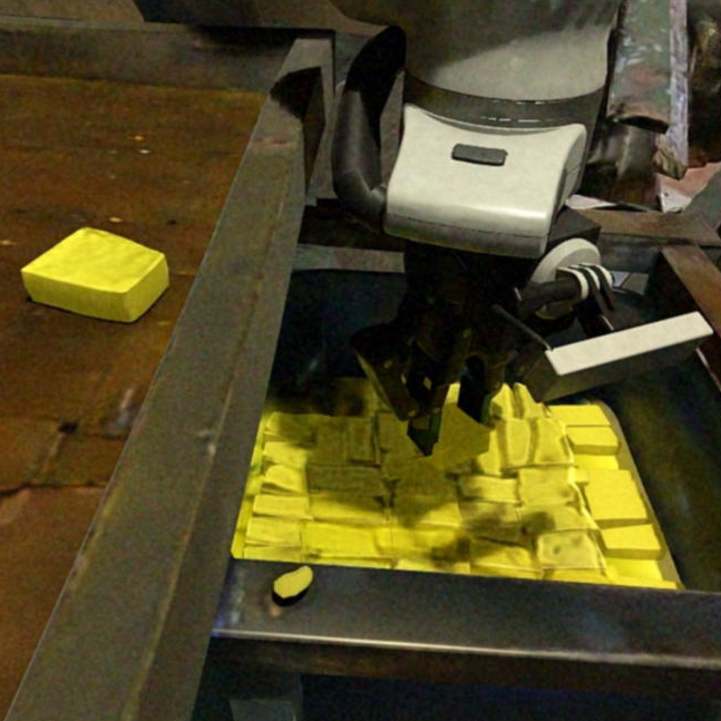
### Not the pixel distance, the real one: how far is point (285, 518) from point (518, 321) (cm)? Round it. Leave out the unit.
21

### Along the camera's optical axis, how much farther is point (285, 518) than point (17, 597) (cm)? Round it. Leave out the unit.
20

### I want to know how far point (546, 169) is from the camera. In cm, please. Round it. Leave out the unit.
25

